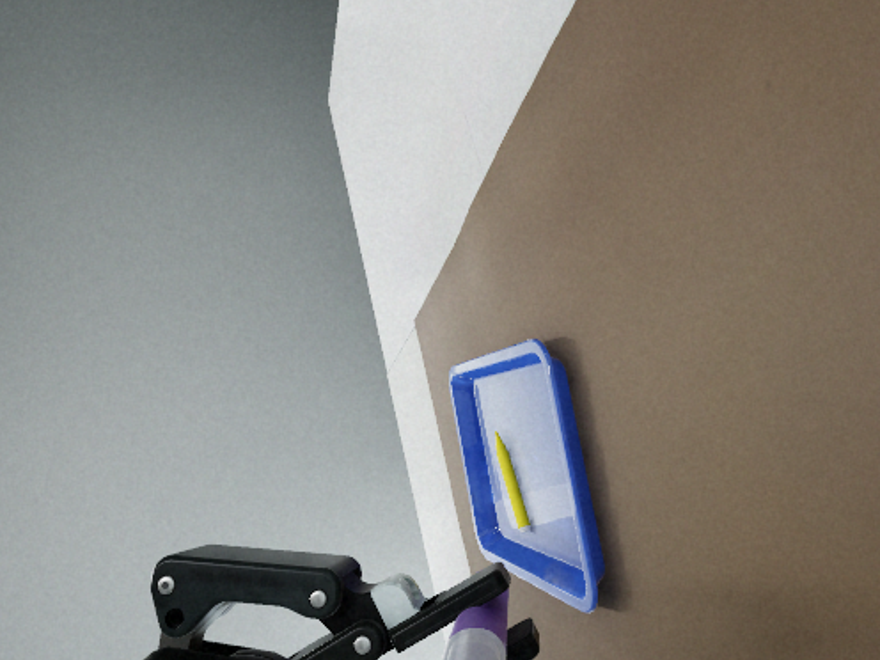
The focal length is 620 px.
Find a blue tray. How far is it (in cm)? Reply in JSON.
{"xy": [559, 538], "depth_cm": 67.8}
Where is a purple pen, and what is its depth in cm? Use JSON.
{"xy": [495, 614], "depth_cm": 17.7}
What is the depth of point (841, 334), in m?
0.327
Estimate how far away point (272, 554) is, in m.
0.203
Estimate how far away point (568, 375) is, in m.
0.614
